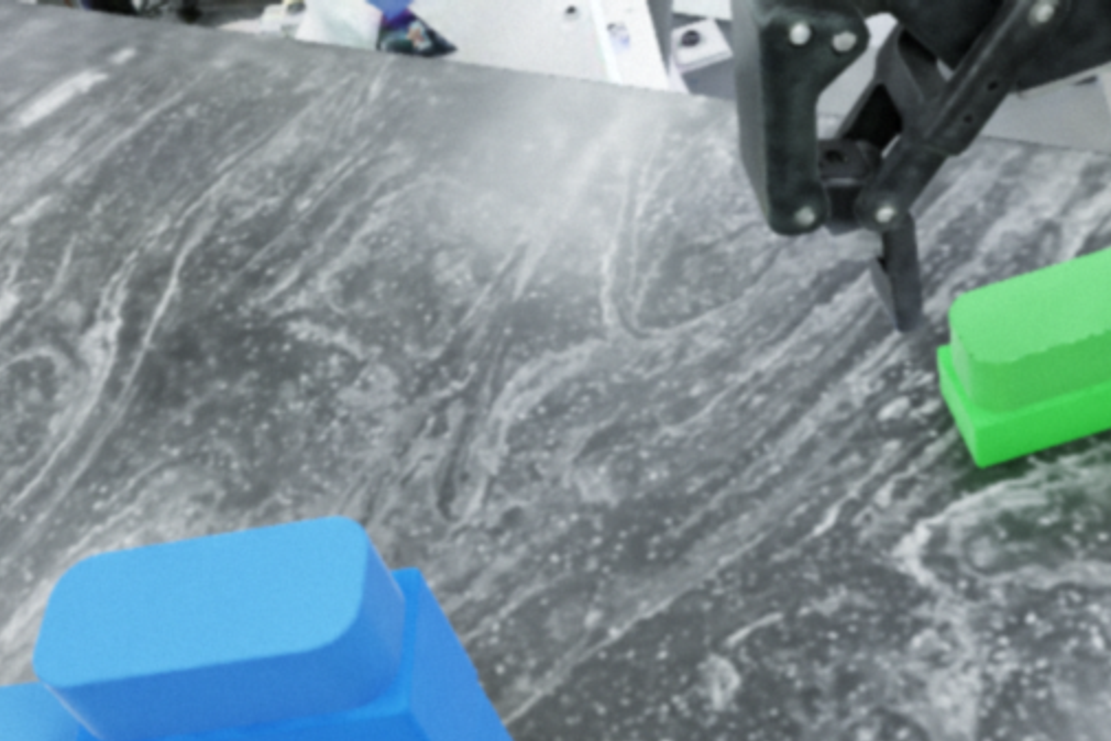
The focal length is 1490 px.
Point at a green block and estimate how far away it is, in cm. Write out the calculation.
Position in the image: (1046, 388)
Endpoints: (1041, 268), (1091, 433)
Size in the image = √((1091 − 1041)² + (433 − 268)²) = 172 px
Real size ≈ 4.8 cm
Distance = focal length × real size / size in the image = 1490 × 4.8 / 172 = 41.6 cm
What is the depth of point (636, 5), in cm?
77.9
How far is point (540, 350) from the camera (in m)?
0.472
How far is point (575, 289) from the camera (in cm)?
48.7
